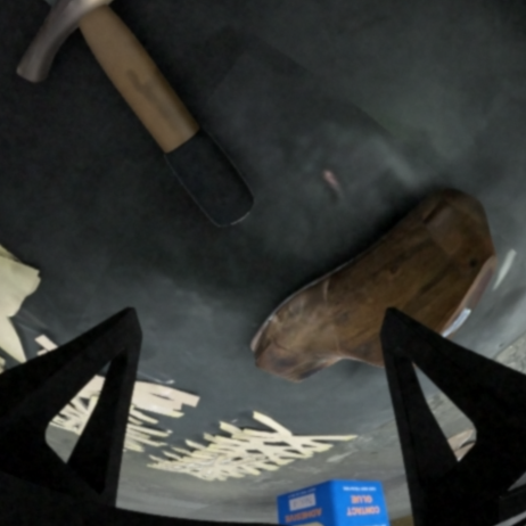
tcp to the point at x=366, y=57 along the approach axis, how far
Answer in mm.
about 128 millimetres

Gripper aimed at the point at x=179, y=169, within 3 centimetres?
no

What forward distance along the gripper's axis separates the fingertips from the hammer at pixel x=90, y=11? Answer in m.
about 0.101 metres

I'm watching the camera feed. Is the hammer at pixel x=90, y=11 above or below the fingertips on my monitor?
above

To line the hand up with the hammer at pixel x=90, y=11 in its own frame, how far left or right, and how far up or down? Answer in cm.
9.5 centimetres left / 12.2 centimetres up

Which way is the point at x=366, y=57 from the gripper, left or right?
right

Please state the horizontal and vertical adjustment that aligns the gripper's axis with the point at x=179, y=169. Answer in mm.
49 millimetres left / 22 millimetres up

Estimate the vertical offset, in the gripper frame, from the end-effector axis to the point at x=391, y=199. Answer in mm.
13 millimetres down

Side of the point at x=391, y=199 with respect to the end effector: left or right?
right

